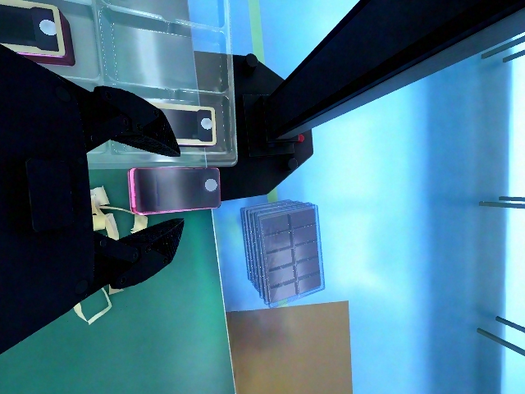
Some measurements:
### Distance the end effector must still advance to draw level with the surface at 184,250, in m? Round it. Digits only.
0.06

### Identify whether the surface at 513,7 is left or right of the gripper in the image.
right

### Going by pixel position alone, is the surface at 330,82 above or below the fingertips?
Above.

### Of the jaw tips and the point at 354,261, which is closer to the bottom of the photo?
The point at 354,261.

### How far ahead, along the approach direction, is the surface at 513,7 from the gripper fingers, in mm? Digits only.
41

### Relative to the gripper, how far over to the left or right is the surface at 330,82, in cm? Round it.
right 22

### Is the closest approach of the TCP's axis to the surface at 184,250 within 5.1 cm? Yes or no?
No.

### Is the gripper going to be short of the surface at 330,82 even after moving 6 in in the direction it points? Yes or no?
Yes.

